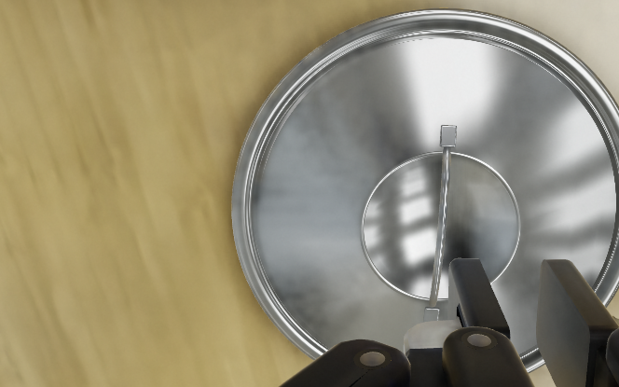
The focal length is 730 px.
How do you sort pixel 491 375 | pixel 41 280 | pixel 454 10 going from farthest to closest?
1. pixel 41 280
2. pixel 454 10
3. pixel 491 375

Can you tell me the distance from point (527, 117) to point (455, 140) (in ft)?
0.071

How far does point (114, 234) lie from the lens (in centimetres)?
22.8

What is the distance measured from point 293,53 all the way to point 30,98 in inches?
3.05

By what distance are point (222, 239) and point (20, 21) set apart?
8.4 centimetres

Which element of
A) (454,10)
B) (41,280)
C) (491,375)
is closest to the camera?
(491,375)

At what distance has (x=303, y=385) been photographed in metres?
0.110

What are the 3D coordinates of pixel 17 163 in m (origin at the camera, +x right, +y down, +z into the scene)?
(-0.086, -0.009, 0.223)

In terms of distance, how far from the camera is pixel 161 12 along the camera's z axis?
20.7 cm

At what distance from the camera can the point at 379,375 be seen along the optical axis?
0.112m

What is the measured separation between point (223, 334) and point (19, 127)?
0.088m

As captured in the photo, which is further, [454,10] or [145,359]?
[145,359]

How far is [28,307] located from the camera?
23.7 cm

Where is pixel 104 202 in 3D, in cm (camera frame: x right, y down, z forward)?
(-6.1, 0.3, 22.5)

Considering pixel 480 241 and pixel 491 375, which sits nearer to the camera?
pixel 491 375

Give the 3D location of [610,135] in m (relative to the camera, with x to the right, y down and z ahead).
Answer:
(0.086, -0.016, 0.203)

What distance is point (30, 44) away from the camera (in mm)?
213

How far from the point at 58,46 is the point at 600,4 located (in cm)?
15.3

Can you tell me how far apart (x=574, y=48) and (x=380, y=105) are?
58 millimetres

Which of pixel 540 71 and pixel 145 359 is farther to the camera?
pixel 145 359

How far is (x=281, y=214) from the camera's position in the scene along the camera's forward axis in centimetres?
21.4

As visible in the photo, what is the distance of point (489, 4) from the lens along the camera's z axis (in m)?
0.200

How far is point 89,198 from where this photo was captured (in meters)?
0.225
